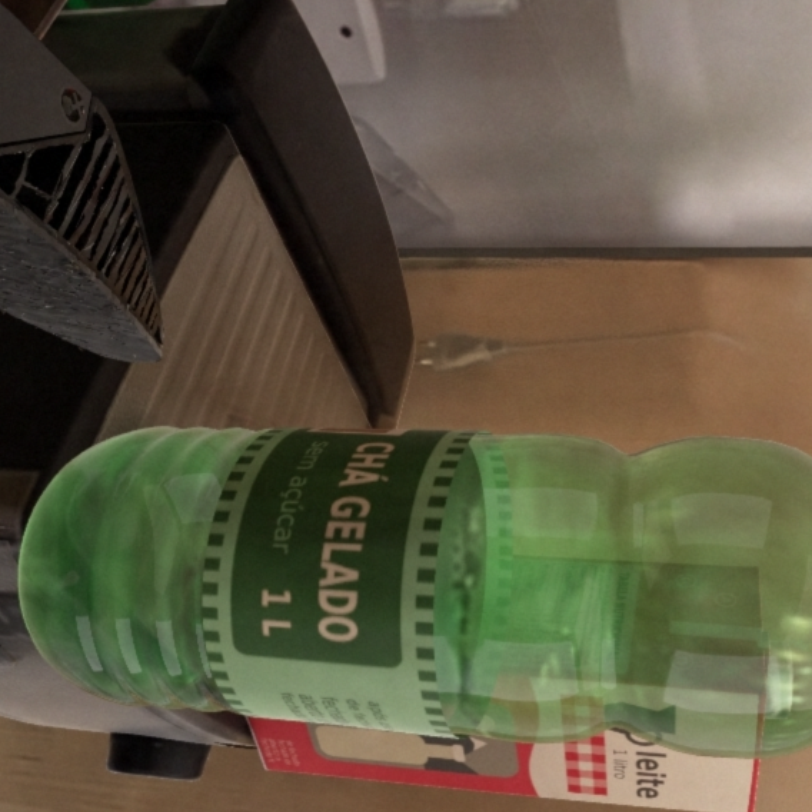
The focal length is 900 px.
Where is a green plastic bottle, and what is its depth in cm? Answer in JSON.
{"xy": [232, 591], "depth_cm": 21.3}
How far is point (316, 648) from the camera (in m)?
0.211
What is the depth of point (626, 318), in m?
0.588
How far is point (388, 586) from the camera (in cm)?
20.6
